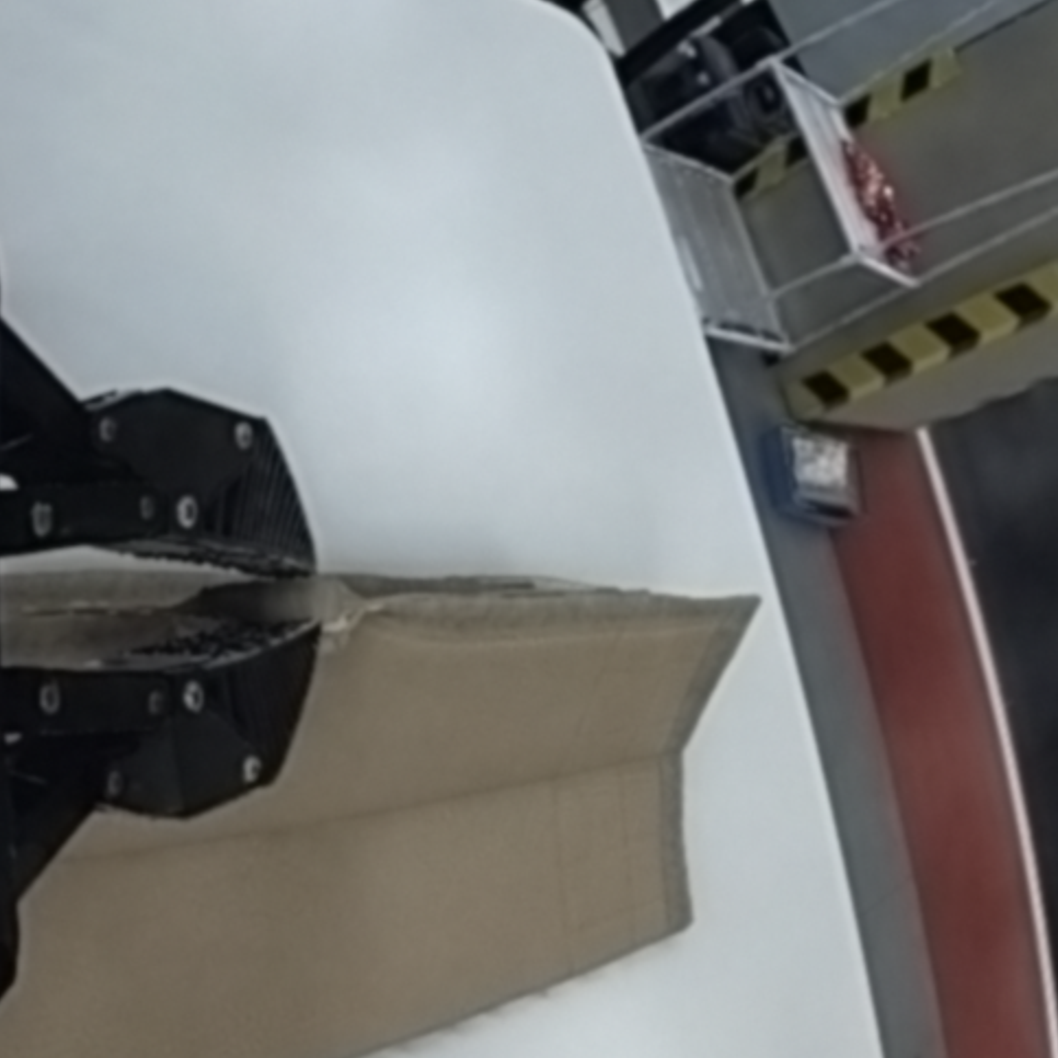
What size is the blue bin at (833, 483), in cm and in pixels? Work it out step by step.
Real size ≈ 23.6 cm
Edge pixels: (808, 429), (822, 523)
Size in the image = √((822 − 808)² + (523 − 429)²) = 95 px
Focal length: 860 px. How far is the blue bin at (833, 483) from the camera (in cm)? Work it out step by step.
Depth = focal length × real size / size in the image = 860 × 23.6 / 95 = 213.6 cm
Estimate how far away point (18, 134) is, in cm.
23.8
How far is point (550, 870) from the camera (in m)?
0.313
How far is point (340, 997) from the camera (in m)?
0.247
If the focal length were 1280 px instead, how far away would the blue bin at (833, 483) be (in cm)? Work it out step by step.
Depth = focal length × real size / size in the image = 1280 × 23.6 / 95 = 318.0 cm
